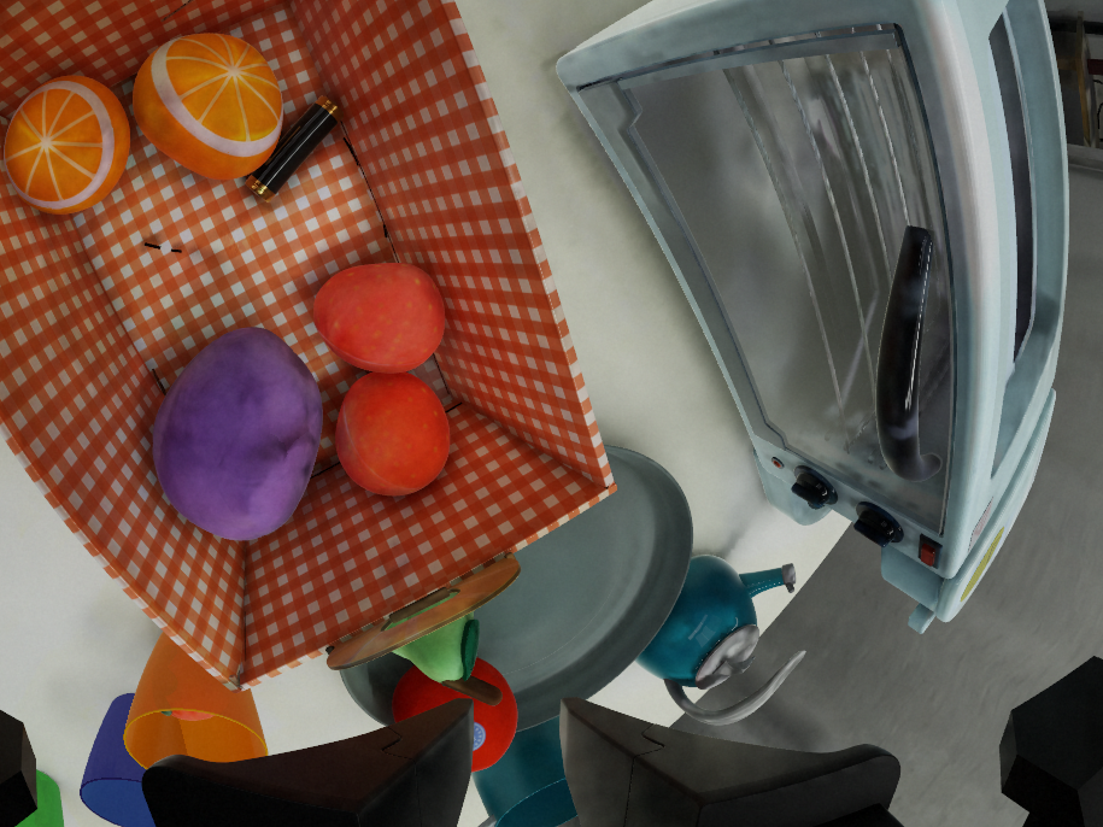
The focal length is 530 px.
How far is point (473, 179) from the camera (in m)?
0.16
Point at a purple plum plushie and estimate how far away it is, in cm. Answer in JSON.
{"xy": [246, 410], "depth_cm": 16.5}
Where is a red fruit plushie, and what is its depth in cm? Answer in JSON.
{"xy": [402, 318], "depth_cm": 19.7}
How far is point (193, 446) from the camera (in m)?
0.16
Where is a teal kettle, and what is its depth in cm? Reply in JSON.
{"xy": [703, 616], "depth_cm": 36.1}
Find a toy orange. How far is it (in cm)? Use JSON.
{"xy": [82, 142], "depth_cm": 12.7}
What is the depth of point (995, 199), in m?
0.10
